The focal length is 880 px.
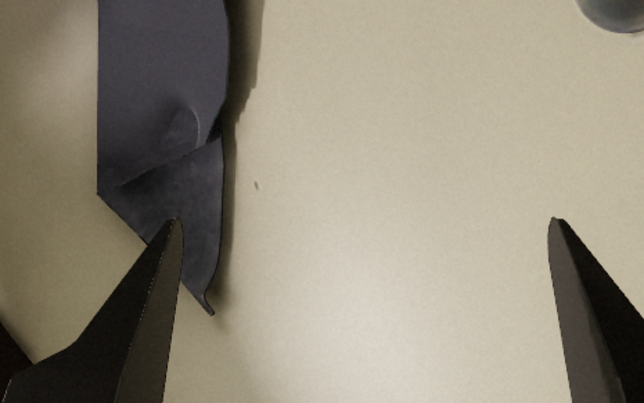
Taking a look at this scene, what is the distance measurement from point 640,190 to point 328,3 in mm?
100

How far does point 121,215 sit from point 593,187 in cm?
16.5

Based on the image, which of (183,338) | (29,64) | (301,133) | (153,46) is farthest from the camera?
(29,64)

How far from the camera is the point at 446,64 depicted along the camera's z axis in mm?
224

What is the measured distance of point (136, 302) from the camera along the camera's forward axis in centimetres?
10.8

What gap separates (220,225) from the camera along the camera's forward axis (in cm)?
27.9

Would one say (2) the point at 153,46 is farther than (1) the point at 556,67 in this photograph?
Yes

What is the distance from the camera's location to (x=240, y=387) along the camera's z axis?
0.290 meters

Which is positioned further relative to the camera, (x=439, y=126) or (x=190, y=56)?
(x=190, y=56)

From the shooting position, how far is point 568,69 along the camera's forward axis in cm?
20.4

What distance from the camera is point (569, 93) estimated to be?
0.205 meters

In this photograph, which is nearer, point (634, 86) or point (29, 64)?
point (634, 86)

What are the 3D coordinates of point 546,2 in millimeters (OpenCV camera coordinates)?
(53, -47, 205)

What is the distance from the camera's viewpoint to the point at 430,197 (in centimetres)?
23.3

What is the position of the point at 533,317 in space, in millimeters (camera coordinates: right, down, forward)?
(53, 29, 220)

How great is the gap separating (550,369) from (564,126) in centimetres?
6.1

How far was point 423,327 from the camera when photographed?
24.2 centimetres

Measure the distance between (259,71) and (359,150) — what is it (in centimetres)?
4.2

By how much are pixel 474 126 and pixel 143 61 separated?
0.117 metres

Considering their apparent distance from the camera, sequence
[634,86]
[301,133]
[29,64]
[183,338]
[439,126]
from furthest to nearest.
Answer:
[29,64], [183,338], [301,133], [439,126], [634,86]

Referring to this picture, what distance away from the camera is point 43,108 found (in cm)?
33.3

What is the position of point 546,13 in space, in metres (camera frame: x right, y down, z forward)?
(0.053, -0.045, 0.205)

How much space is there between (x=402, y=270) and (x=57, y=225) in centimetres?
15.6
